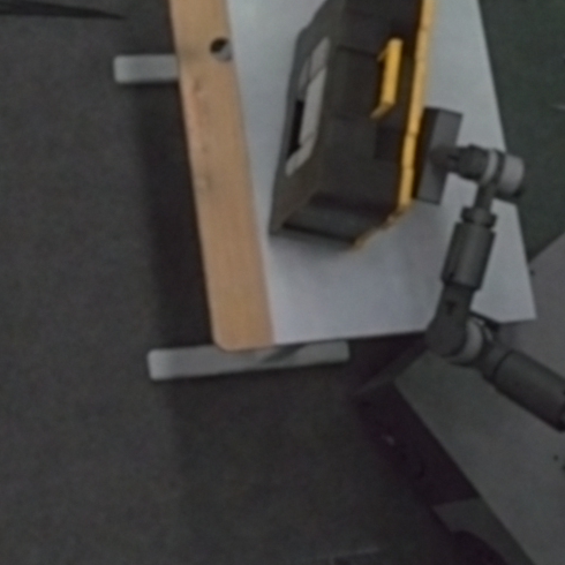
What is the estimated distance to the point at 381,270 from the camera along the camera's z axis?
8.795ft

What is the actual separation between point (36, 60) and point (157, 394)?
77.9 cm

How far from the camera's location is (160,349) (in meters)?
3.188

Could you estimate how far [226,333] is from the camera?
2596mm

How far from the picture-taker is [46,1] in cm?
328.3

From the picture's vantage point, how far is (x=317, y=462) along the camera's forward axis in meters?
3.233

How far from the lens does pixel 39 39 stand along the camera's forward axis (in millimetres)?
3259

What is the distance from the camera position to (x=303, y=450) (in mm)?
3230

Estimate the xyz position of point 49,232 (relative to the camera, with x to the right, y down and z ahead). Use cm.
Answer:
(-49.8, -10.7, 317.3)

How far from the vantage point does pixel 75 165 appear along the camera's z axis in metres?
3.221

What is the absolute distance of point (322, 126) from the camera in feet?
7.870

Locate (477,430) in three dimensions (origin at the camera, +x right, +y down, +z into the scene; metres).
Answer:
(0.388, 0.292, 3.002)

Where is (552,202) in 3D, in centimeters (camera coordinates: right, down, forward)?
(63.8, -19.0, 353.3)
